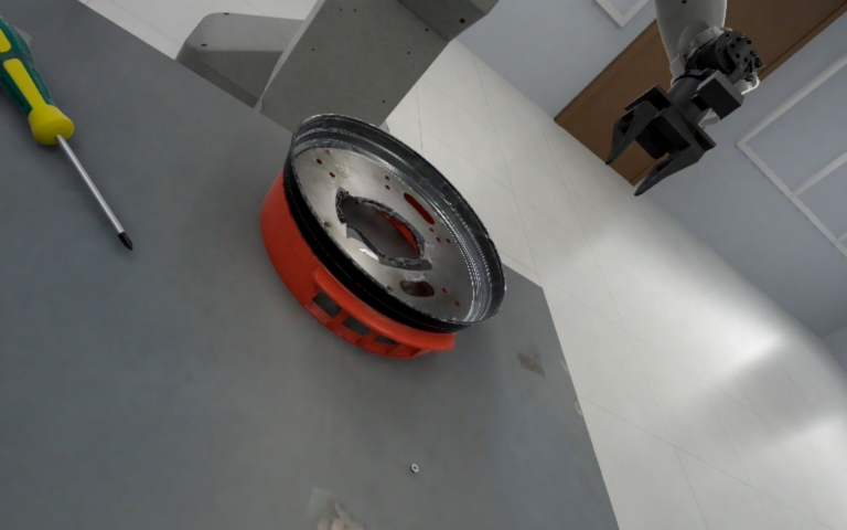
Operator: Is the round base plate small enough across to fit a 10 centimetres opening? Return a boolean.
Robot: False
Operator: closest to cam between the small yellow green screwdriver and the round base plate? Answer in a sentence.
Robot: Between the small yellow green screwdriver and the round base plate, the one closer to the camera is the small yellow green screwdriver.
